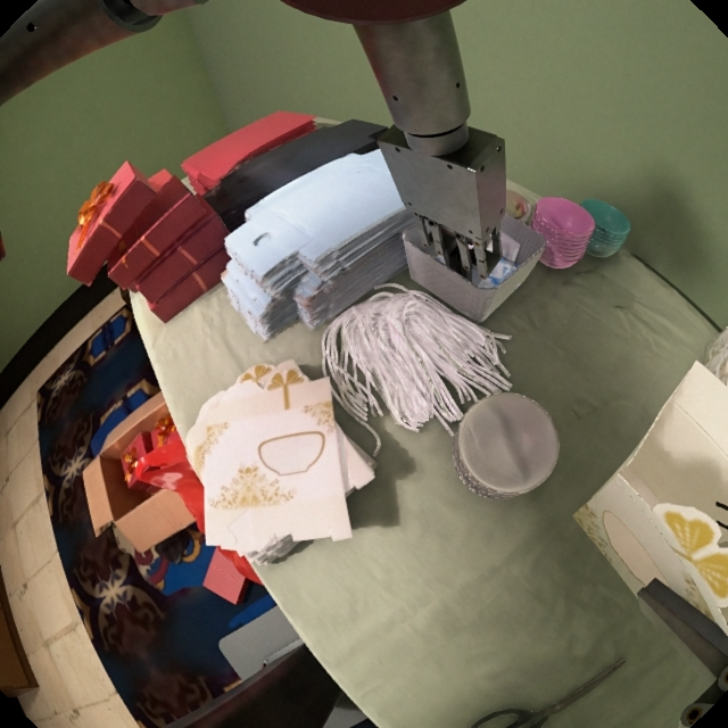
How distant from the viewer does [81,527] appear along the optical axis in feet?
3.03

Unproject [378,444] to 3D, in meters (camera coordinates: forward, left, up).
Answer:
(0.308, -0.013, -0.075)

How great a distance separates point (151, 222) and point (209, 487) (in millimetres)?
338

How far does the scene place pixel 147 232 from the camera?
34.4cm

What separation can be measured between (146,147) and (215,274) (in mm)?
1596

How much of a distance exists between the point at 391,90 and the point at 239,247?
0.946 ft

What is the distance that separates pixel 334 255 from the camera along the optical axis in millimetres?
339

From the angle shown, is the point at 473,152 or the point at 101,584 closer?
the point at 473,152

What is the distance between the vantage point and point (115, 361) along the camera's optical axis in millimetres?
1333

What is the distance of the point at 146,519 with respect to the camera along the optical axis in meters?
0.76

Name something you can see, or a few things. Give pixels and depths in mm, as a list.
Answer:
- grey plastic basket [530,246]: 364 mm
- teal bowl [607,222]: 382 mm
- white floral paper [262,490]: 271 mm

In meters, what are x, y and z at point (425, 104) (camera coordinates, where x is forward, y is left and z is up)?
(0.141, -0.033, 0.139)

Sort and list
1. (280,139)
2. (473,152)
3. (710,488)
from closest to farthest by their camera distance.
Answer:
(710,488), (473,152), (280,139)

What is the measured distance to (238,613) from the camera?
76.3 centimetres

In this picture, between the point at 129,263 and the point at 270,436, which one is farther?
the point at 129,263

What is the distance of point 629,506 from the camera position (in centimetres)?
10.3

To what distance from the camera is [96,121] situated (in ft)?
3.17

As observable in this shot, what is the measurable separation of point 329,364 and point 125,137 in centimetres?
183.5
